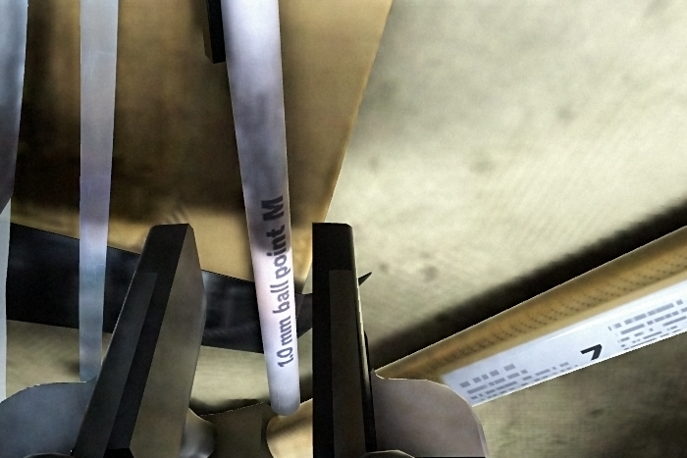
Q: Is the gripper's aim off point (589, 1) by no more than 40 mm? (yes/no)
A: No.
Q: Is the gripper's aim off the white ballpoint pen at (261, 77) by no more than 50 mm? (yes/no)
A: Yes.
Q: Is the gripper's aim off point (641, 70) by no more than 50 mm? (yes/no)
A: No.
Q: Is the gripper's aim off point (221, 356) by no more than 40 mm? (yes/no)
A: No.
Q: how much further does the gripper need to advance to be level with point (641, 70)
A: About 3.7 cm.
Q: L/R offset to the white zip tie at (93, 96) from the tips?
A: Left 2.7 cm.
